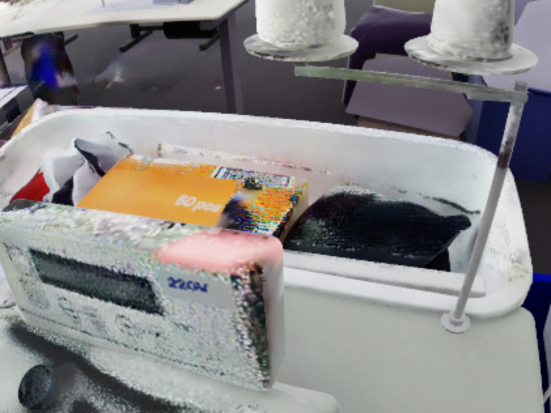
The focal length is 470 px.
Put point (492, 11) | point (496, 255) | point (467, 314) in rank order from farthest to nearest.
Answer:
point (496, 255) → point (467, 314) → point (492, 11)

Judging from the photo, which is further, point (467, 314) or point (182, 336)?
point (467, 314)

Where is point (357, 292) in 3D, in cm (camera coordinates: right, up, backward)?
(8.9, -9.3, -50.3)

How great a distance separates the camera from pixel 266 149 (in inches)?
33.28

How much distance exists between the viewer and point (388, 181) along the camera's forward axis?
31.36 inches

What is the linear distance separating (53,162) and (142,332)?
0.752 meters

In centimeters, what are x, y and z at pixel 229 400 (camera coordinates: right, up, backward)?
(-2.1, -8.3, -19.2)

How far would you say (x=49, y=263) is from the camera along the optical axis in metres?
0.204

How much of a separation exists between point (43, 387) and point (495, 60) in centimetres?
30.7

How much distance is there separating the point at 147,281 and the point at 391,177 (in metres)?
0.659

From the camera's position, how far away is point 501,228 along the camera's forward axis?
58.8 cm

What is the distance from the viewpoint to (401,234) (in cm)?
64.7

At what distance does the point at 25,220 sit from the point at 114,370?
0.270 ft

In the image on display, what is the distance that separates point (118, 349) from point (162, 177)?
553 millimetres

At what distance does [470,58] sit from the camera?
10.30 inches

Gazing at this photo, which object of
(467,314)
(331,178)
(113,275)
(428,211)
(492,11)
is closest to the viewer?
(113,275)

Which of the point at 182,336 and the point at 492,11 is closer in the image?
the point at 182,336

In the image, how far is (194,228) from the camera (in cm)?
19.2

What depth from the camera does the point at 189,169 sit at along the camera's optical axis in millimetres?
758

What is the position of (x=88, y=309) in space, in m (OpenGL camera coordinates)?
(-0.090, -0.047, -0.209)

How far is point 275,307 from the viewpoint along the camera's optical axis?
18.4 cm

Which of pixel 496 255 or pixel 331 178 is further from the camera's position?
pixel 331 178
